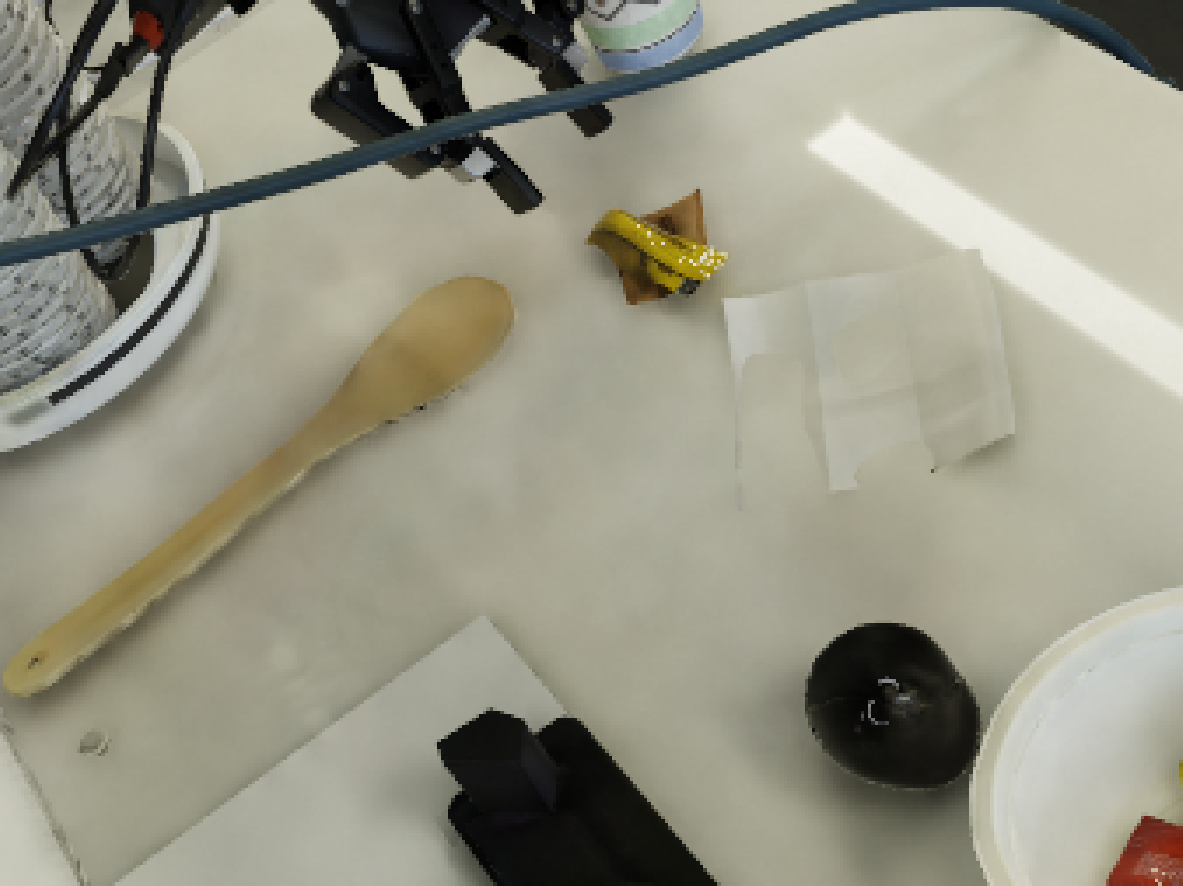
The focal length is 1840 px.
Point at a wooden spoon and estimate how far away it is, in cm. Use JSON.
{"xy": [481, 323], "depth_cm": 88.1}
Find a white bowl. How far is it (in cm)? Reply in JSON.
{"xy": [1163, 705], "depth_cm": 62.1}
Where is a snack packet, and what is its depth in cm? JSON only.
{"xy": [670, 250], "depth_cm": 84.5}
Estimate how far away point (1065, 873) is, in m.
0.61
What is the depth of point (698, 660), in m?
0.72
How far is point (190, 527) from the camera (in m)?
0.85
